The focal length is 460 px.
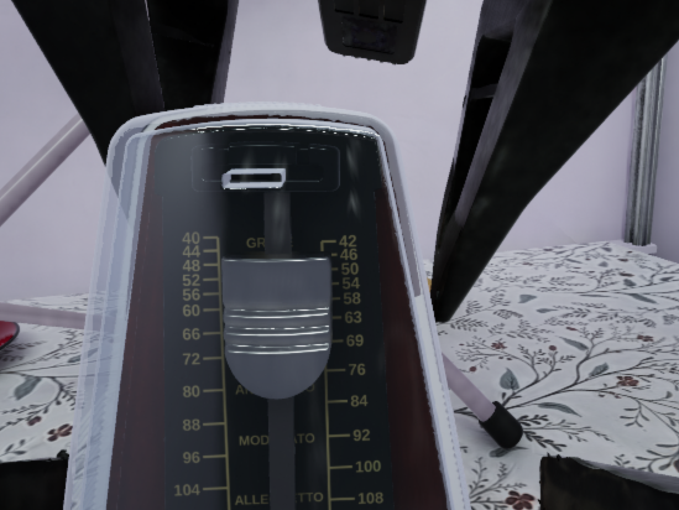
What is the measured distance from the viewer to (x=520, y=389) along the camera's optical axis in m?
0.345

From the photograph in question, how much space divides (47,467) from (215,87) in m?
0.075

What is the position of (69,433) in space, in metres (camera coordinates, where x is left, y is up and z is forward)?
(0.179, -0.119, 0.339)

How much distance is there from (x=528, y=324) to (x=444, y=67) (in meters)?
0.403

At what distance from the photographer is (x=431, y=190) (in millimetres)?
698

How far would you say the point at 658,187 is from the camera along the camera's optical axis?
72.1cm

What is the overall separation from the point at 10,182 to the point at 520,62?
299 mm

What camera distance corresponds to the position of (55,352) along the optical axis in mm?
466

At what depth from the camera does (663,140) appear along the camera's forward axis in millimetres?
699

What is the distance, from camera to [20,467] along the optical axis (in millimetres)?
69

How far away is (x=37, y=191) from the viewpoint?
0.616 metres

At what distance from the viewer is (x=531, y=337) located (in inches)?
16.73

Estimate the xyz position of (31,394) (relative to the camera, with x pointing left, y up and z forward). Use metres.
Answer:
(0.237, -0.107, 0.394)

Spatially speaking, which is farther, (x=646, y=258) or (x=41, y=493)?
(x=646, y=258)

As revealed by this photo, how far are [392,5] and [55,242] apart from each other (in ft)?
2.061

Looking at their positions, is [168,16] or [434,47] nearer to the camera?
[168,16]

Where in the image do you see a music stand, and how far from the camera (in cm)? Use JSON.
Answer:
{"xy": [63, 141], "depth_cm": 28.4}

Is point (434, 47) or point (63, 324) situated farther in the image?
point (434, 47)
